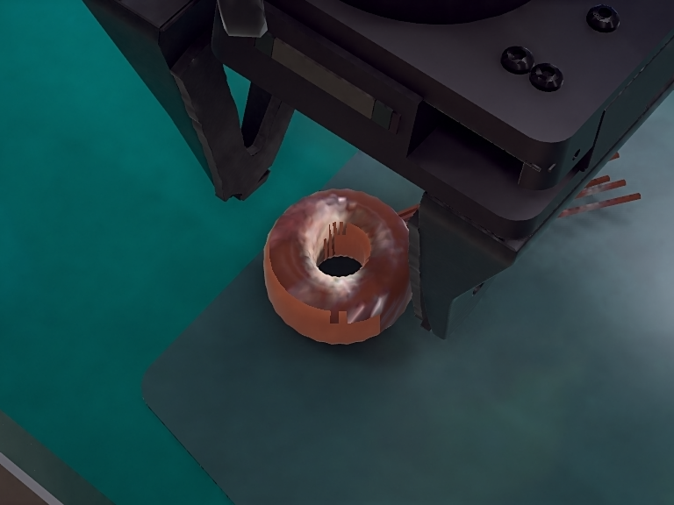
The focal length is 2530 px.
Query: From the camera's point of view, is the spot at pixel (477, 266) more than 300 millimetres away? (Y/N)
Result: Y.
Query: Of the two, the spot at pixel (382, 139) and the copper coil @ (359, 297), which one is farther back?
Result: copper coil @ (359, 297)
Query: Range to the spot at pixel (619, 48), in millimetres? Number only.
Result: 445
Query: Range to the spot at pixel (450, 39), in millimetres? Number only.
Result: 441
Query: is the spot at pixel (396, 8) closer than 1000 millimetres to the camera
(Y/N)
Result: Y.
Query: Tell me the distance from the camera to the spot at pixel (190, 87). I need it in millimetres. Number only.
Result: 488
